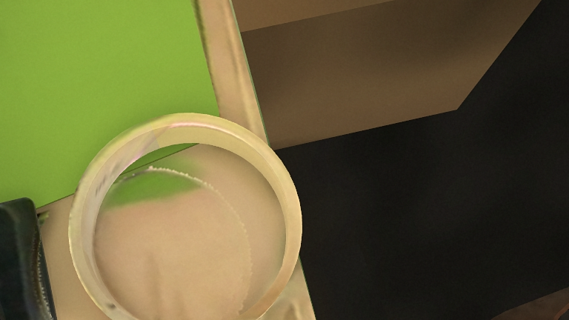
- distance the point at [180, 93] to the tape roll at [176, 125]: 3 centimeters
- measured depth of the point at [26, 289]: 31 centimeters
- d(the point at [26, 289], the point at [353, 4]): 37 centimeters
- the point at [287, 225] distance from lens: 32 centimeters
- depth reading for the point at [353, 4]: 61 centimeters
